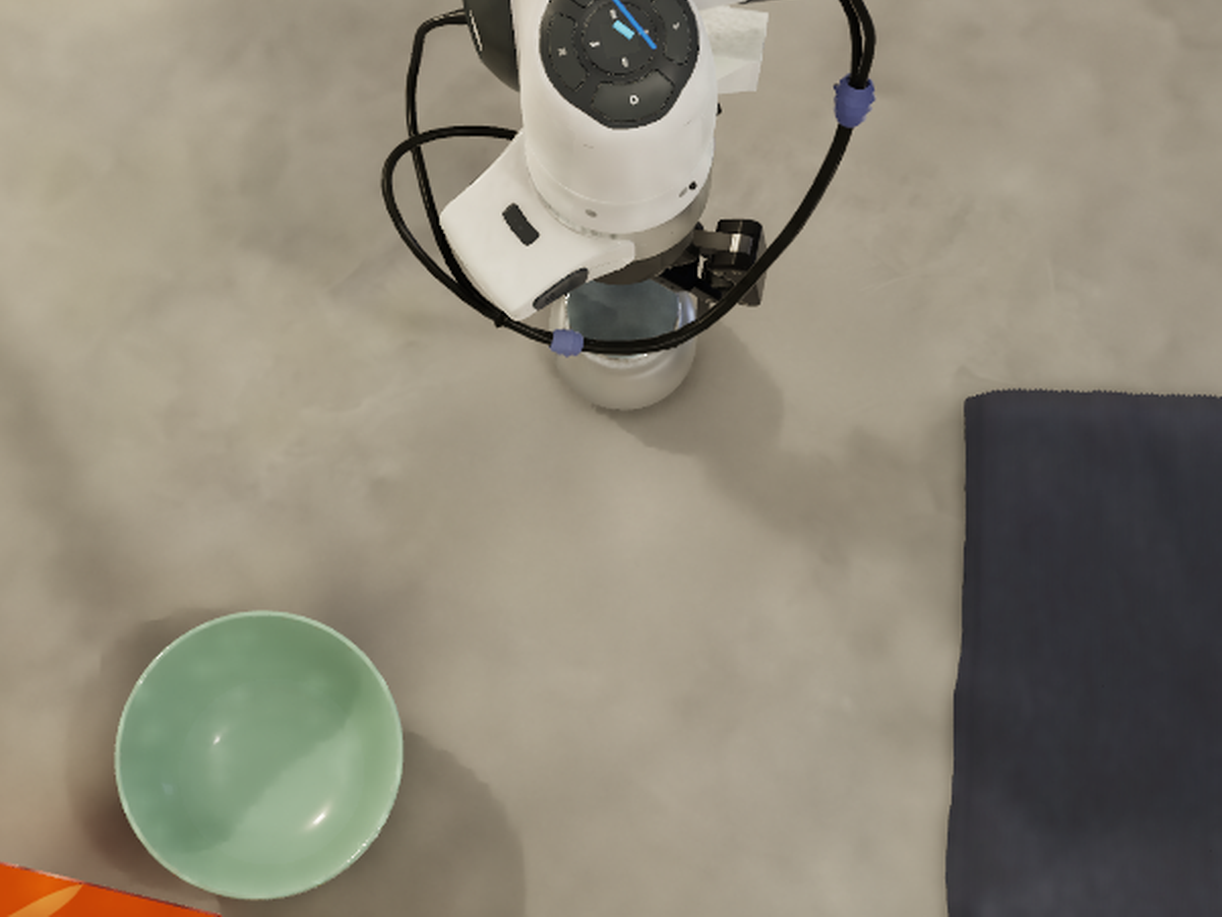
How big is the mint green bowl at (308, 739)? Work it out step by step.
Real size ≈ 15.1 cm
Edge pixels: (259, 610), (259, 900)
Size in the image = 900 - 610 = 290 px
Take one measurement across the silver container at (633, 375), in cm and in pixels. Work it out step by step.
Real size ≈ 6.8 cm
Edge pixels: (567, 383), (688, 370)
Size in the image = √((688 - 567)² + (383 - 370)²) = 122 px
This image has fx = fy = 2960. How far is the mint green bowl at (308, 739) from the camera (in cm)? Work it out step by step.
Distance = focal length · real size / size in the image = 2960 · 15.1 / 290 = 154.1 cm
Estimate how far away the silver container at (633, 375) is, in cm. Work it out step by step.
Distance = focal length · real size / size in the image = 2960 · 6.8 / 122 = 165.0 cm
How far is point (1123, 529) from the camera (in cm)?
162.2
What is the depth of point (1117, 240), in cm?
167.4
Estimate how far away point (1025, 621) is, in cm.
161.0
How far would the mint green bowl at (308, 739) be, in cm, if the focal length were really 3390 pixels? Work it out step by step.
Distance = focal length · real size / size in the image = 3390 · 15.1 / 290 = 176.5 cm
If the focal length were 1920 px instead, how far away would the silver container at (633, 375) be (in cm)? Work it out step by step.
Distance = focal length · real size / size in the image = 1920 · 6.8 / 122 = 107.0 cm
